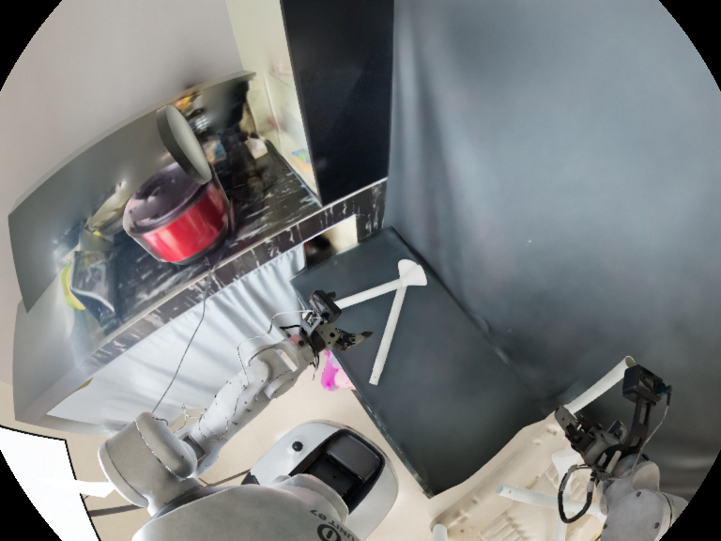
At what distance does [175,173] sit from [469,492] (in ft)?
3.657

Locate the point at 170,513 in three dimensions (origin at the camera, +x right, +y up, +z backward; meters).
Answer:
(-0.209, -0.267, -0.168)

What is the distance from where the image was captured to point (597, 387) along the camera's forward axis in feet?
1.199

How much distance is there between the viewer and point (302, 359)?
545mm

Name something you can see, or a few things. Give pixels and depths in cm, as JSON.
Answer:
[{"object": "red cooking pot", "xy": [194, 204], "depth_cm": 58.0}]

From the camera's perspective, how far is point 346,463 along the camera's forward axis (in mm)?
1064

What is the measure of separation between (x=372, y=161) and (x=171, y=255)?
636mm

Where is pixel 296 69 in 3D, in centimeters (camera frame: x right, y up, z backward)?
(-12.9, 40.2, -44.5)

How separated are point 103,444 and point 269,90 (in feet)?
3.154

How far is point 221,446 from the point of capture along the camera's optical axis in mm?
480

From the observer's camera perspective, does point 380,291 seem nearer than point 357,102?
No

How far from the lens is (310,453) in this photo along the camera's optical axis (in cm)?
98.8

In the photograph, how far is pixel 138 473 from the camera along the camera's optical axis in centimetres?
20.1

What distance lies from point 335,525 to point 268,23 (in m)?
0.964

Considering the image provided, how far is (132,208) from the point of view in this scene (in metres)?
0.584

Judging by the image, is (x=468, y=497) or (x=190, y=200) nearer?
(x=468, y=497)

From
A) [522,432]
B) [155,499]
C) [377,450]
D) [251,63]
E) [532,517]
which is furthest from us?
[377,450]

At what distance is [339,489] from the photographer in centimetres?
96.5
